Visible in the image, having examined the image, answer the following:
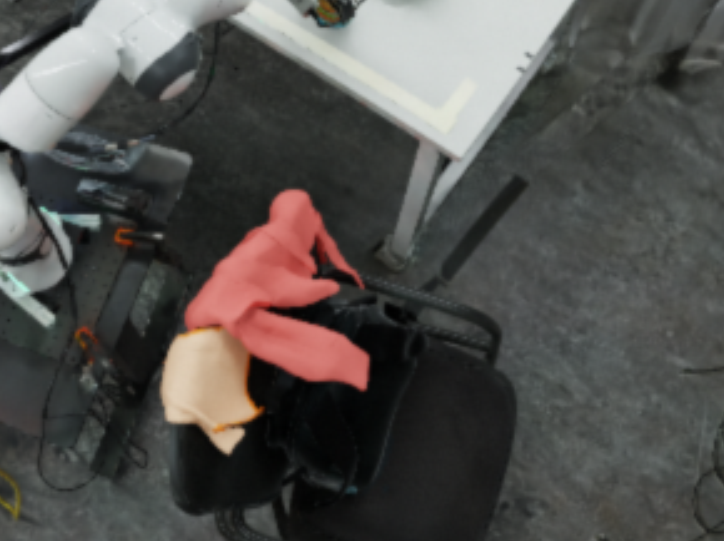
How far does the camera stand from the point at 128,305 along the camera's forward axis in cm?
142.6

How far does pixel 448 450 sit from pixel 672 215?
4.057ft

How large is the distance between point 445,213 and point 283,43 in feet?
3.013

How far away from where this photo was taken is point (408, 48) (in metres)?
1.622

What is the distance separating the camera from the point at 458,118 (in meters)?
1.569

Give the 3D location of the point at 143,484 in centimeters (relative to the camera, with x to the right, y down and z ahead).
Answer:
(-56.6, 58.4, 201.9)

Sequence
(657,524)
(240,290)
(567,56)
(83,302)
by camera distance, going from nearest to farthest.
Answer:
(240,290), (83,302), (657,524), (567,56)

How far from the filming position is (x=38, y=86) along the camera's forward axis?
0.982 meters

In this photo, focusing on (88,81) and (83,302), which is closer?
(88,81)

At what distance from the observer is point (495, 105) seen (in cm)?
158.6

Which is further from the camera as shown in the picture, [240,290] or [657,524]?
[657,524]

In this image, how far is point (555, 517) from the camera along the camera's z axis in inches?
81.57

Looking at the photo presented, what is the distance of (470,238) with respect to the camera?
234.4 cm

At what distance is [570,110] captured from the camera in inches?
99.68

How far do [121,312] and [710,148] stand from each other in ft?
6.665

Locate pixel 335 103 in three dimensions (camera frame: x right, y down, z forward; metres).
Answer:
(-0.080, -0.529, 2.477)

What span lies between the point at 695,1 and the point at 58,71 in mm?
2180
